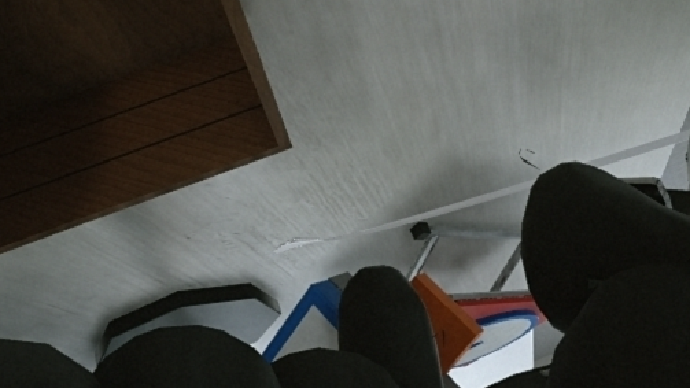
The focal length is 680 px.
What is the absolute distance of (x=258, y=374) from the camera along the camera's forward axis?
63 mm

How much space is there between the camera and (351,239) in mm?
540

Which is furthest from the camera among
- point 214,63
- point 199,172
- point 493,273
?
point 493,273

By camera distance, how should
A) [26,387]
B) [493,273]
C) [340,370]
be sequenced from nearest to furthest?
[26,387] → [340,370] → [493,273]

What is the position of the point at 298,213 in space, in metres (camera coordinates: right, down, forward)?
(-0.033, 0.013, 0.470)

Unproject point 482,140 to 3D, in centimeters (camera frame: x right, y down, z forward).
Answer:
(9.3, -3.7, 46.9)

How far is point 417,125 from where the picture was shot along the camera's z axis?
42.2 cm

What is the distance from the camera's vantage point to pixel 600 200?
0.283ft

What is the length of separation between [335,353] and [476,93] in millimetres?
354

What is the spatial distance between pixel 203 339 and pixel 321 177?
375 mm

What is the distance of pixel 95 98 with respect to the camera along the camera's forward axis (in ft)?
0.933

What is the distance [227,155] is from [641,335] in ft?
0.706

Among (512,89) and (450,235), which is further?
(450,235)

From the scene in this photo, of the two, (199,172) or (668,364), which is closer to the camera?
(668,364)

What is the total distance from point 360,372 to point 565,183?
4.0 cm

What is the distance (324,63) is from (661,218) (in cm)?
27.0

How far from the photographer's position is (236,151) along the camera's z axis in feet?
0.868

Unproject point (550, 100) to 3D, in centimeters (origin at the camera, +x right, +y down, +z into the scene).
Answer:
(13.5, -6.2, 45.3)

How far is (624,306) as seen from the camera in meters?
0.069

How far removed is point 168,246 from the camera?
17.59 inches

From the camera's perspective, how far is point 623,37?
41.5 centimetres

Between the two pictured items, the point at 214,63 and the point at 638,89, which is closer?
the point at 214,63

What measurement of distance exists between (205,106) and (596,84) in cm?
28.8
